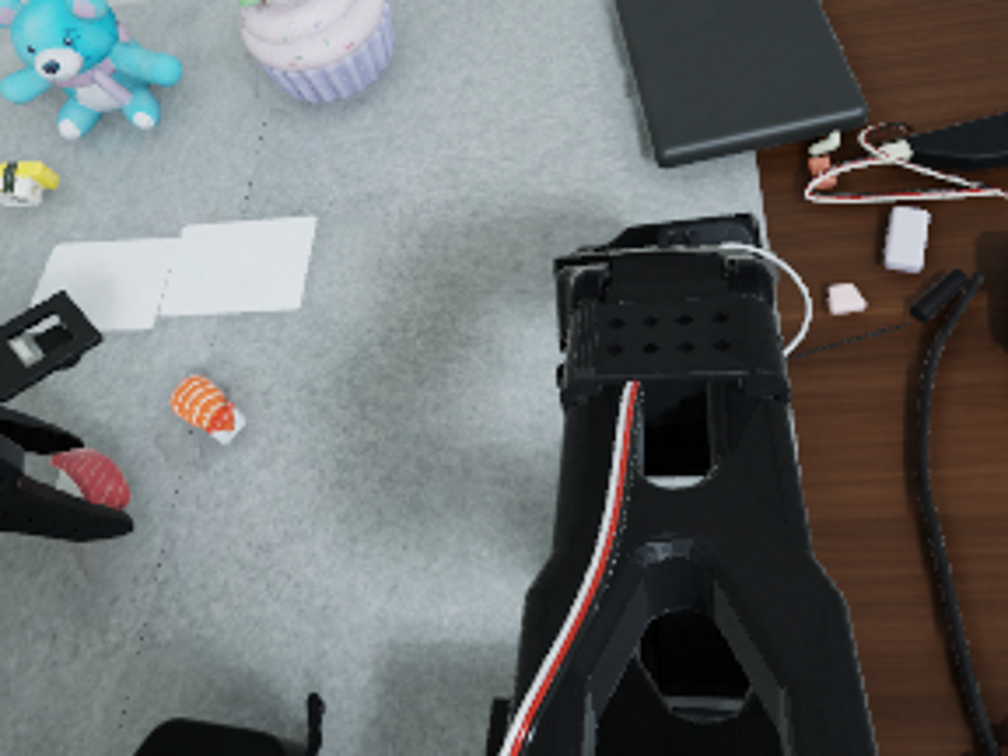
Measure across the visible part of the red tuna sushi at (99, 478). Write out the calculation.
Real span ≈ 4.0 cm
Edges: (49, 458), (129, 490)
Span in the image = √((129 − 49)² + (490 − 458)²) = 86 px
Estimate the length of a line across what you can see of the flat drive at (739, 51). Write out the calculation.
Real span ≈ 11.2 cm
Edges: (633, 78), (832, 29)
Span in the image = √((832 − 633)² + (78 − 29)²) = 205 px
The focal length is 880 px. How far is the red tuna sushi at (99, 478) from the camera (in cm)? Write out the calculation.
Distance = focal length × real span / span in the image = 880 × 4.0 / 86 = 40.9 cm
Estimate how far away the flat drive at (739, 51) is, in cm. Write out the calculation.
Distance = focal length × real span / span in the image = 880 × 11.2 / 205 = 48.1 cm
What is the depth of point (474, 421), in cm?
43.0
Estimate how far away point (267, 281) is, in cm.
50.1
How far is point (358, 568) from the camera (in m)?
0.40
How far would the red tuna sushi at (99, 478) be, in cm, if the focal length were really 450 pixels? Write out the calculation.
Distance = focal length × real span / span in the image = 450 × 4.0 / 86 = 20.9 cm
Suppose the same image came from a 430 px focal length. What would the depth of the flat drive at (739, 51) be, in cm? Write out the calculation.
Distance = focal length × real span / span in the image = 430 × 11.2 / 205 = 23.5 cm
